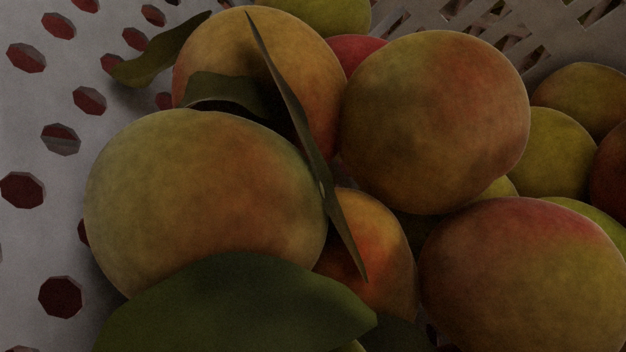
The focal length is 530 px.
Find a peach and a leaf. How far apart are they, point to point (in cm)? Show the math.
Peach: pixel (411, 144), depth ≈ 14.1 cm
Leaf: pixel (249, 91), depth ≈ 14.2 cm
Gap in the image plane ≈ 4.5 cm
Depth gap = 14.2 - 14.1 = 0.1 cm
Straight-line distance = √(gap in the image plane² + depth gap²) = √(4.5² + 0.1²) = 4.5 cm
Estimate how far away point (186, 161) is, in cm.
11.2
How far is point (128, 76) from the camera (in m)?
0.17
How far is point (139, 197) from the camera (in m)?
0.11
